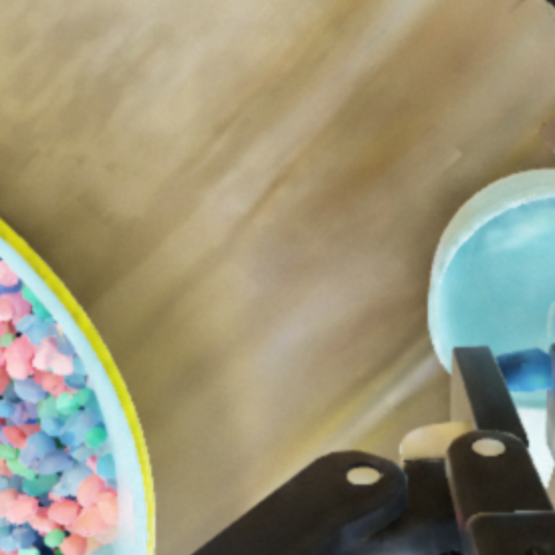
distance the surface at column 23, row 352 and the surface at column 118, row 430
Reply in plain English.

In the real scene, the surface at column 23, row 352 and the surface at column 118, row 430 are separated by 3.9 centimetres, point to point.

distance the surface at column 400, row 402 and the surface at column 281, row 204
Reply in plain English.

In the real scene, the surface at column 400, row 402 and the surface at column 281, row 204 are separated by 6.7 centimetres, point to point.

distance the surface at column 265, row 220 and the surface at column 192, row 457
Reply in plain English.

In the real scene, the surface at column 265, row 220 and the surface at column 192, row 457 are separated by 7.4 centimetres, point to point.

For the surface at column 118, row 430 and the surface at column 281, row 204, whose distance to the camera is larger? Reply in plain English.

In this photo, of the surface at column 118, row 430 and the surface at column 281, row 204, the more distant one is the surface at column 281, row 204.

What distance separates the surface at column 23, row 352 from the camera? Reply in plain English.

Seen from the camera, the surface at column 23, row 352 lies at a depth of 20.5 centimetres.

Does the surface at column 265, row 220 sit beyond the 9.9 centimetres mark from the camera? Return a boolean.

true

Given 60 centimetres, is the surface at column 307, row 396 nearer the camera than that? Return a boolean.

true

